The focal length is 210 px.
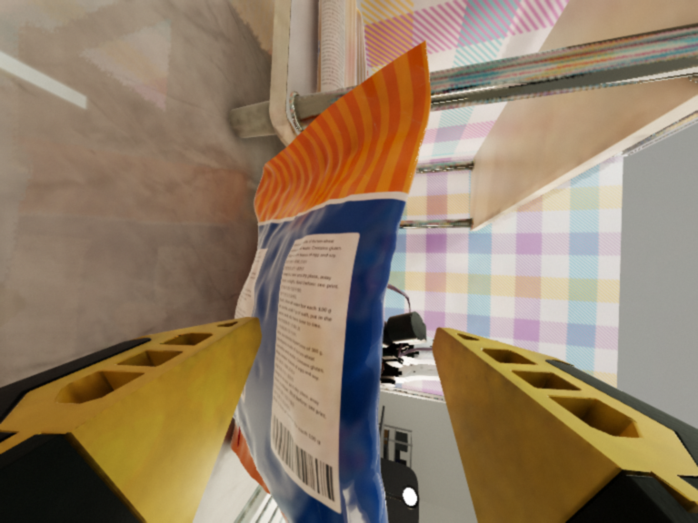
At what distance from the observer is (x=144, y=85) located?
0.131 metres

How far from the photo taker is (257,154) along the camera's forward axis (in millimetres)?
230

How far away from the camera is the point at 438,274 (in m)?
0.934

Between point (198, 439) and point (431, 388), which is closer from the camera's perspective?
point (198, 439)

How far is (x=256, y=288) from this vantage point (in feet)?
0.499

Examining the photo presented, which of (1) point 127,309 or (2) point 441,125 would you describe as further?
(2) point 441,125

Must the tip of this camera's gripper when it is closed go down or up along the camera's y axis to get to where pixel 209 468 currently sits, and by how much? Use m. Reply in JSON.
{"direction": "down", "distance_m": 0.033}

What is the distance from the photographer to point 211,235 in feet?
0.584

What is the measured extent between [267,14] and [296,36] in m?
0.120

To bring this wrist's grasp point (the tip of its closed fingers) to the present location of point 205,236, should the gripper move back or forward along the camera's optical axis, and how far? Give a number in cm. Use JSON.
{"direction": "forward", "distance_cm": 7.9}

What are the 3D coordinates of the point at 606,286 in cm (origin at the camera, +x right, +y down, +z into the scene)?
(96.6, 9.4, 78.3)

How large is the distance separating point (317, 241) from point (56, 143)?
130 millimetres

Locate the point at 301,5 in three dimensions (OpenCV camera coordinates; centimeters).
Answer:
(-4.2, -22.5, 18.3)

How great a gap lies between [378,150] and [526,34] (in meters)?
0.580

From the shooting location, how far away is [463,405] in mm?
69

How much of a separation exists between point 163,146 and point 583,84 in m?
0.277

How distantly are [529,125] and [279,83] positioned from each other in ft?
1.164

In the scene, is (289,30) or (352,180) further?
(289,30)

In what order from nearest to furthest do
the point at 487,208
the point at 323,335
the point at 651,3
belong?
the point at 323,335, the point at 651,3, the point at 487,208

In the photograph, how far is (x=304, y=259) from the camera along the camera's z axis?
0.355 feet

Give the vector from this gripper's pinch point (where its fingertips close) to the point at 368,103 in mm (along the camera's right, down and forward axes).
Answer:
(12, -121, 23)

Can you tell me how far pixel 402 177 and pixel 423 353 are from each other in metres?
0.476

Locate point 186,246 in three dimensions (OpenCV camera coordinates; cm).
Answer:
(-12.3, -1.1, 15.8)

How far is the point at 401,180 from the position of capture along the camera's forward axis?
0.096m

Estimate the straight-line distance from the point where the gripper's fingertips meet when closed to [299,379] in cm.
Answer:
3.3

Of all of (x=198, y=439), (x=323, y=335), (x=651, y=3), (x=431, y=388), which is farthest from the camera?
(x=431, y=388)

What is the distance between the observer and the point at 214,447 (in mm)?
67
